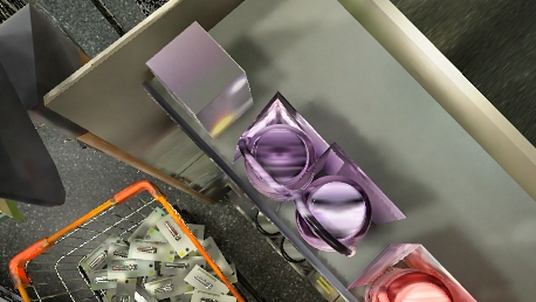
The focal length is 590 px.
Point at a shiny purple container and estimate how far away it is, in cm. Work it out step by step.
Location: (272, 167)
Opposite edges: (250, 181), (308, 123)
Span in pixels = sqrt((308 - 250)**2 + (181 - 123)**2) = 82 px
Real span ~ 8.9 cm
Distance = focal length * real span / span in pixels = 590 * 8.9 / 82 = 64.0 cm
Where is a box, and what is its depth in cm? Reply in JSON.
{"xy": [183, 67], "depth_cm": 61.6}
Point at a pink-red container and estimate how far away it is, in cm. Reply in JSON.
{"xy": [425, 289], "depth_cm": 56.1}
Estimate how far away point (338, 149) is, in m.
0.573
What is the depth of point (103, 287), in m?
1.585
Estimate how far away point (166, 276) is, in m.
1.629
